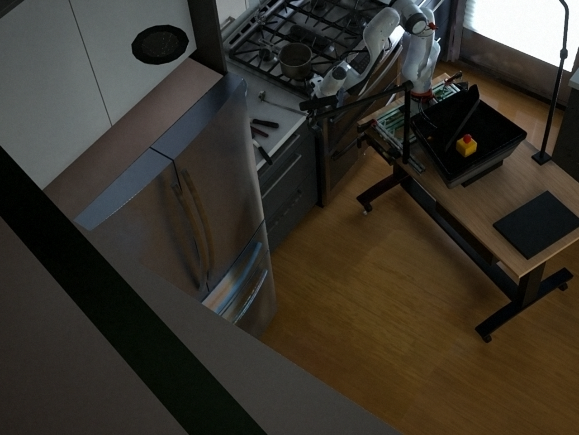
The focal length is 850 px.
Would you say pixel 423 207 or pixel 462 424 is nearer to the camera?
pixel 462 424

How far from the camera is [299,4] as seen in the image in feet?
15.52

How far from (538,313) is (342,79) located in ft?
5.62

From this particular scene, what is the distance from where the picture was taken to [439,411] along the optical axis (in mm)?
4213

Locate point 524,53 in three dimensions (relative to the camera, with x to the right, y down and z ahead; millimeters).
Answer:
(1446, -1007, 5196)

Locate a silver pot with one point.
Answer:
(293,67)

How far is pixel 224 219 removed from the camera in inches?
137.63

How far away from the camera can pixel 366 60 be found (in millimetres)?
4406

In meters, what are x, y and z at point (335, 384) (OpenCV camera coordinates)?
(0.237, 0.855, 4.329)

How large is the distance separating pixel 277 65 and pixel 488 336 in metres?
1.78

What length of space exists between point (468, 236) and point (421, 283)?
590 mm

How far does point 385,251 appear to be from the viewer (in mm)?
4785

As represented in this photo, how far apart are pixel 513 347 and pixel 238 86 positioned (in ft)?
7.10

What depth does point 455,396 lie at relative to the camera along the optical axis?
13.962 feet

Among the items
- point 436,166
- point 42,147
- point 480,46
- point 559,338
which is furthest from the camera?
point 480,46

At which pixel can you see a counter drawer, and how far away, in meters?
(296, 204), 4.694 meters

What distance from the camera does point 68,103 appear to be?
2769 millimetres

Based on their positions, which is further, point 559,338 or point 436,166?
point 559,338

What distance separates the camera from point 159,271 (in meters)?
3.26
